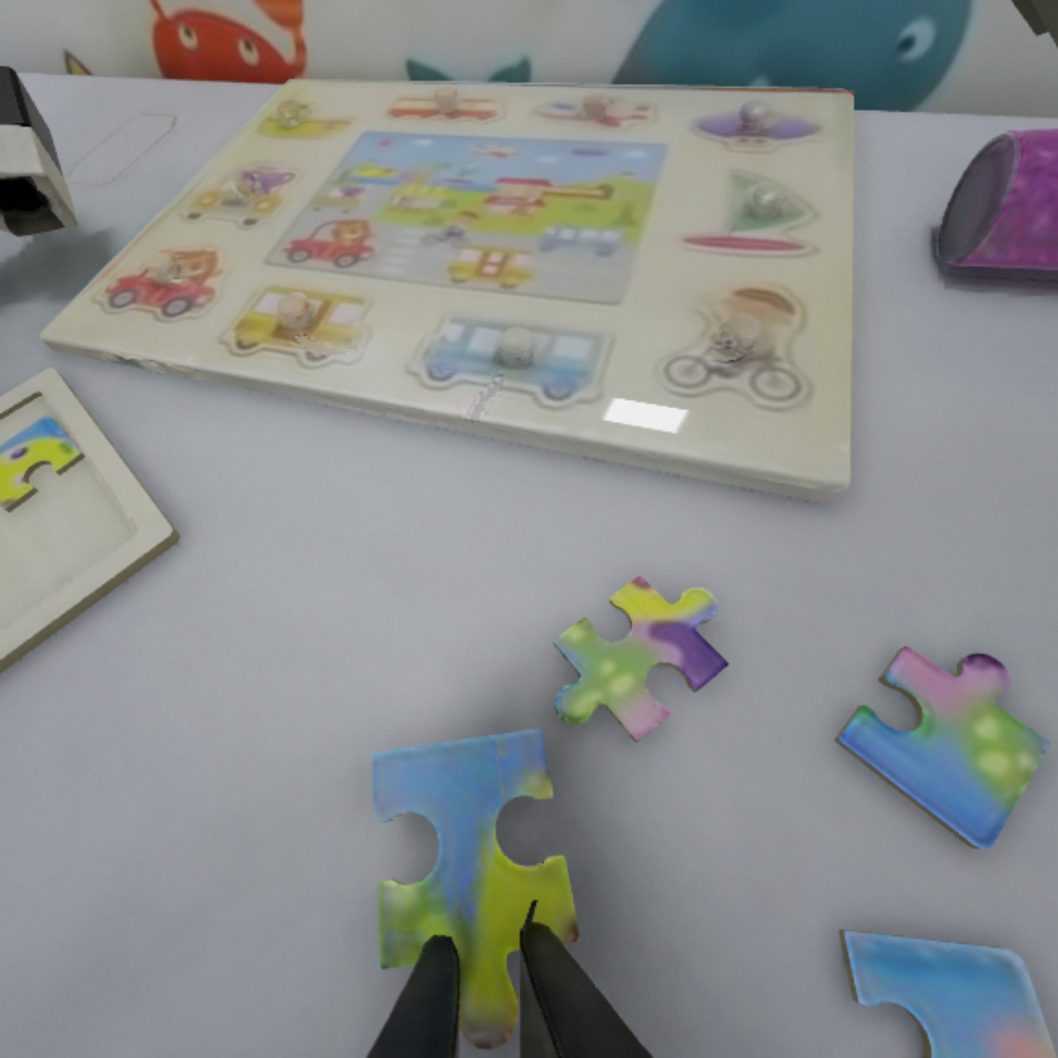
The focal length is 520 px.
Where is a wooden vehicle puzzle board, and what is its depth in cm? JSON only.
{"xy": [708, 289], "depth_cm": 16.9}
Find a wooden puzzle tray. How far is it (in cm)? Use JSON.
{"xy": [4, 590], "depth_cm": 15.9}
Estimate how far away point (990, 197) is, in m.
0.164
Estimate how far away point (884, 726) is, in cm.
11.5
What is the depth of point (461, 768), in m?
0.088
